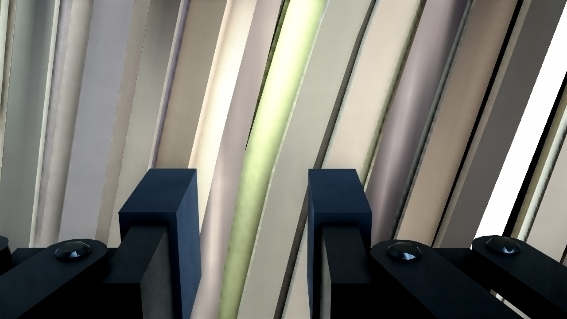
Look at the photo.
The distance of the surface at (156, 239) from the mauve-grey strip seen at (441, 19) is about 0.08m.
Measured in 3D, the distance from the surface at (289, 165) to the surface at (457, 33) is 0.05m.
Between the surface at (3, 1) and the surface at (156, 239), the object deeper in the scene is the surface at (3, 1).
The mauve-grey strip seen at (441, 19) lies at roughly 0.12m from the camera.
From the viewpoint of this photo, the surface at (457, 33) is 0.13m away.
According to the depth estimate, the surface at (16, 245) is 0.14m from the camera.
